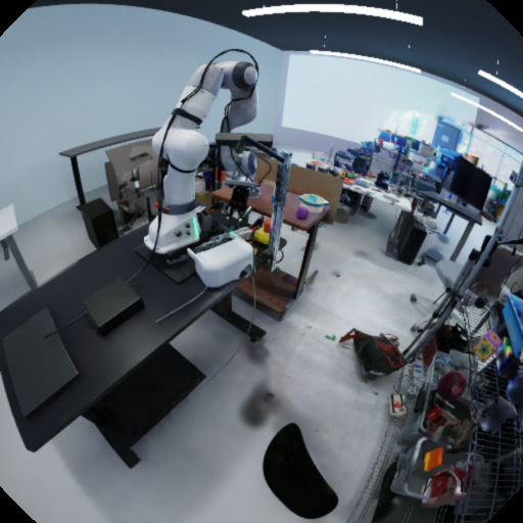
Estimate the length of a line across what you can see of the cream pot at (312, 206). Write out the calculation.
True size: about 14.0 cm
Edges: (298, 196), (322, 208)
Size in the image = sqrt((322 - 298)^2 + (208 - 196)^2) = 27 px
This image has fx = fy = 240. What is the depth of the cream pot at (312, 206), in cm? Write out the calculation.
Distance from the camera = focal length * true size / size in the image = 240 * 14.0 / 27 = 124.4 cm
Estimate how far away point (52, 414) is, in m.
0.340
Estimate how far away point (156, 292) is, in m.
0.724
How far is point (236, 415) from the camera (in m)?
1.031
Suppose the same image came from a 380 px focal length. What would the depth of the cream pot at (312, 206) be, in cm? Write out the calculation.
Distance from the camera = focal length * true size / size in the image = 380 * 14.0 / 27 = 197.0 cm
